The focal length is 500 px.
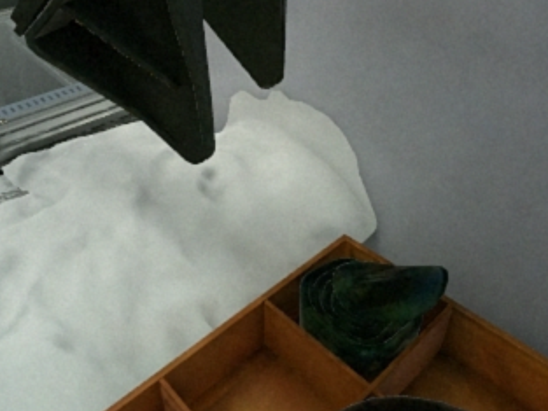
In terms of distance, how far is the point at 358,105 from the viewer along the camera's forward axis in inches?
15.80

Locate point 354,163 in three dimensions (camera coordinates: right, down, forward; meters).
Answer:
(0.066, -0.036, 0.431)

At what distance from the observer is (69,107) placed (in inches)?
25.40

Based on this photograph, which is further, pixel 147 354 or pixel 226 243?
pixel 226 243

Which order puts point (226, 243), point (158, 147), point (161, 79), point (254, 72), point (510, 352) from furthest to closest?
point (158, 147) → point (226, 243) → point (510, 352) → point (254, 72) → point (161, 79)

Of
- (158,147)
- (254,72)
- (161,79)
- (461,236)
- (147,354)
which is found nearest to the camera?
(161,79)

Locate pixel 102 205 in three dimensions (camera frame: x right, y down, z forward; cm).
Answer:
(-15.6, 0.0, 44.6)

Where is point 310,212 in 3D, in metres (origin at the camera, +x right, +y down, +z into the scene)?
(0.030, 0.005, 0.443)

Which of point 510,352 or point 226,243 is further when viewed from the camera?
point 226,243

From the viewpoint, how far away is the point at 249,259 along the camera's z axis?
1.368 ft

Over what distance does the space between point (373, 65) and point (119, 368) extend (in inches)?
10.89

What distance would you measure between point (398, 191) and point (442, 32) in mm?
132

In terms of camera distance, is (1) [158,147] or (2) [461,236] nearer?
(2) [461,236]

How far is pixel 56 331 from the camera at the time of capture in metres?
0.342

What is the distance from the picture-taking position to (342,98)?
41.0 cm

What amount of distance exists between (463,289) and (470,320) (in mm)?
74

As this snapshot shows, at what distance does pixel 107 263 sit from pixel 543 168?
0.305 metres

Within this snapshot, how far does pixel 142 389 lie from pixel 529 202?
0.844ft

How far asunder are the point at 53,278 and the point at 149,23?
0.284m

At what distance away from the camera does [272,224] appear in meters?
0.437

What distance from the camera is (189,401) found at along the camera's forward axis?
0.327 m

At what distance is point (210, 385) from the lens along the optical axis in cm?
33.8

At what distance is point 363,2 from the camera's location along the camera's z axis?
1.161ft
